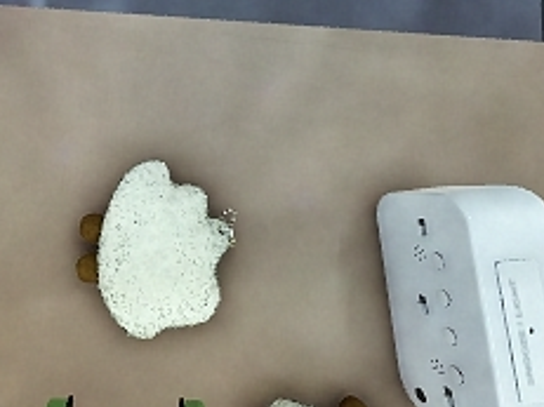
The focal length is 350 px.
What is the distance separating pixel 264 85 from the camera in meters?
0.260

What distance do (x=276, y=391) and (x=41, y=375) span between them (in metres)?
0.157

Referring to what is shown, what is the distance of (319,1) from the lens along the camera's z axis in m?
1.234

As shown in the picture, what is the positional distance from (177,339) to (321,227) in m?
0.126

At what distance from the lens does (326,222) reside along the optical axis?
0.277m

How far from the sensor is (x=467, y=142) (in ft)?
1.024

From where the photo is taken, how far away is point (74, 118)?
21.2 cm

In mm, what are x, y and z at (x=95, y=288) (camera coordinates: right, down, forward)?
(-122, 58, 223)

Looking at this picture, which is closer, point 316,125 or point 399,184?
point 316,125

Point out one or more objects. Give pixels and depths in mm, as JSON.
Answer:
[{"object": "white digital clock", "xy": [474, 290], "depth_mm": 229}, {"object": "white plush", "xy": [151, 283], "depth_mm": 203}]

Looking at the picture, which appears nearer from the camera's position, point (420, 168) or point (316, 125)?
point (316, 125)

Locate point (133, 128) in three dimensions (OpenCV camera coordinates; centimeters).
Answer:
(-10.0, -5.4, 22.7)

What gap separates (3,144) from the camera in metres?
0.195

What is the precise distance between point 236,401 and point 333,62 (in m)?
0.246

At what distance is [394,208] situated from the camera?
0.883 ft

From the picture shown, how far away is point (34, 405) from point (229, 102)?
0.245 m

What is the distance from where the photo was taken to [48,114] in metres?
0.205
